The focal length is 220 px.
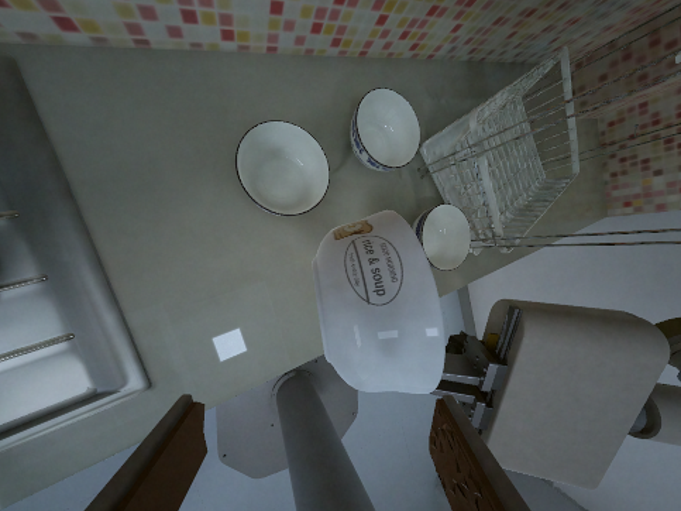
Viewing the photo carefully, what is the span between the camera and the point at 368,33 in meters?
0.431

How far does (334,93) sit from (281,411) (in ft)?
3.059

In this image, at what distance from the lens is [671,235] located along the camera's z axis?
0.847 m

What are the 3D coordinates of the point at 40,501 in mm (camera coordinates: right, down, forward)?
(-1231, 1007, 811)

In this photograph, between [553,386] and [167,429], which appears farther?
[553,386]

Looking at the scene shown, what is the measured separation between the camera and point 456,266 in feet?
1.689

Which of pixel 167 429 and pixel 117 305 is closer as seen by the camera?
pixel 167 429

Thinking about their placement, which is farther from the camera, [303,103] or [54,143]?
[303,103]

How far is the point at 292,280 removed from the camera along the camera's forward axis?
0.428 metres

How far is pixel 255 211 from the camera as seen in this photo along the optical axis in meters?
0.399

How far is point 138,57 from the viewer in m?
0.329

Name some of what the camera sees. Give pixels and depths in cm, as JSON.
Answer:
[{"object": "white dish rack", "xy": [491, 189], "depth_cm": 45.3}, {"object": "white bowl", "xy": [368, 338], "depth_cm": 11.6}]

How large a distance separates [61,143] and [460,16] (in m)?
0.737

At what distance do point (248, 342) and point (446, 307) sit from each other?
65.36 inches

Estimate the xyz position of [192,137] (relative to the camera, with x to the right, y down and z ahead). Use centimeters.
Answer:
(-25.1, -19.7, 35.8)

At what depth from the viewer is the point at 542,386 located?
0.160 metres

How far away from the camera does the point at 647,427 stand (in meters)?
0.167

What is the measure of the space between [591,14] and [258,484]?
88.33 inches
